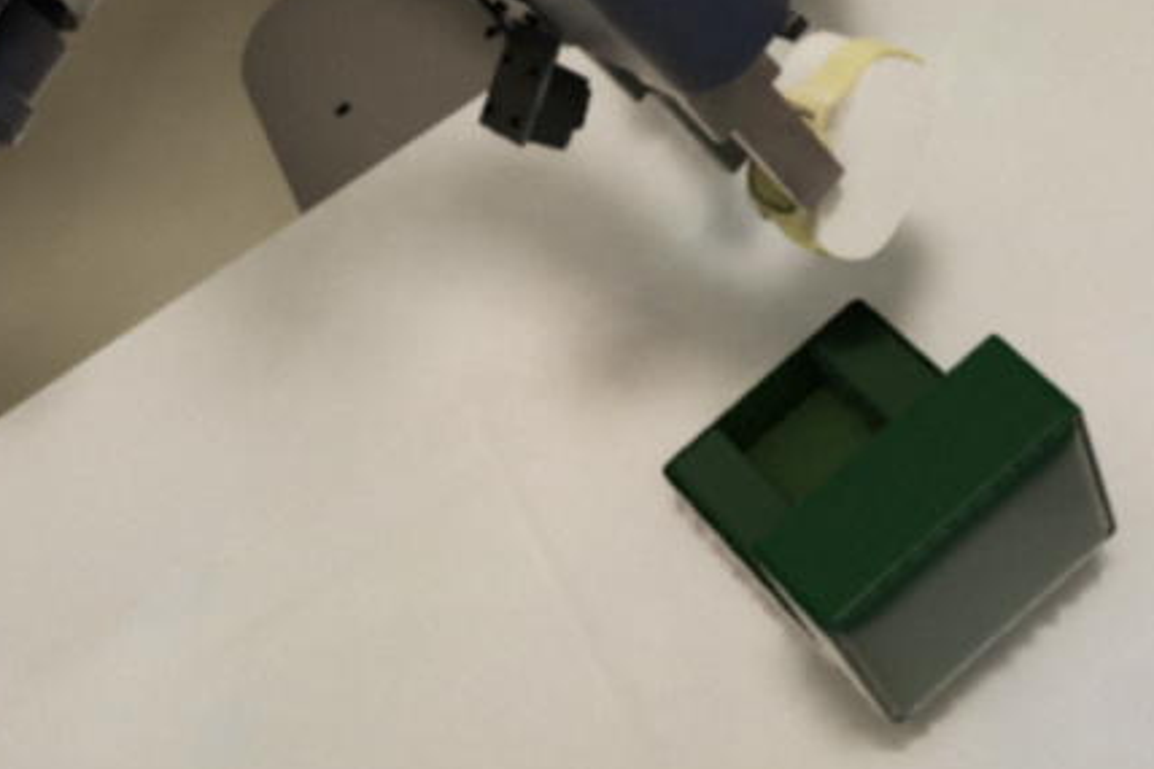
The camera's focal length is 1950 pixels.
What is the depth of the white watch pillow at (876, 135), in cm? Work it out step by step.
Actual size: about 7.0 cm
Endpoints: (842, 258), (899, 57)
Size in the image = sqrt((899 - 842)^2 + (258 - 57)^2) = 209 px
Depth = focal length * actual size / size in the image = 1950 * 7.0 / 209 = 65.3 cm
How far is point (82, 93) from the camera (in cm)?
224.9
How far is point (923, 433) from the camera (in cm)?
59.7
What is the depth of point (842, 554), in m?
0.589
